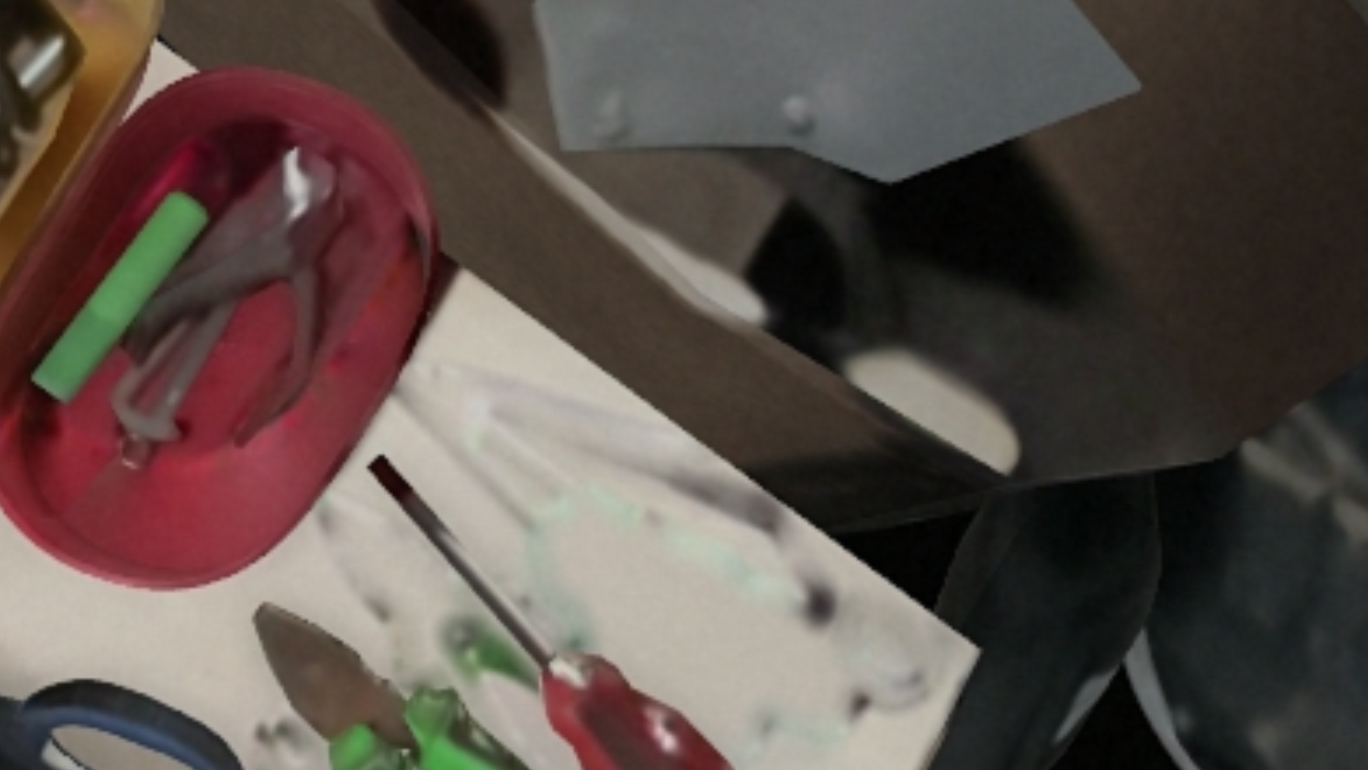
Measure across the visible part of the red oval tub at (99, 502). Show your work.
Actual size: about 18.4 cm
Edge pixels: (60, 563), (354, 98)
Apparent size = sqrt((354 - 60)^2 + (563 - 98)^2) = 550 px
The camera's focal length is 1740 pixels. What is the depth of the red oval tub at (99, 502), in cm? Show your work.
Depth = focal length * actual size / apparent size = 1740 * 18.4 / 550 = 58.2 cm
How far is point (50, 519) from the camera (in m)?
0.588
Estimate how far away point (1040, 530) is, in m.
0.768
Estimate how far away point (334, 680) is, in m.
0.595
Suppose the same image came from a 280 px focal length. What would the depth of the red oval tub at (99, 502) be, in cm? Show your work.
Depth = focal length * actual size / apparent size = 280 * 18.4 / 550 = 9.4 cm
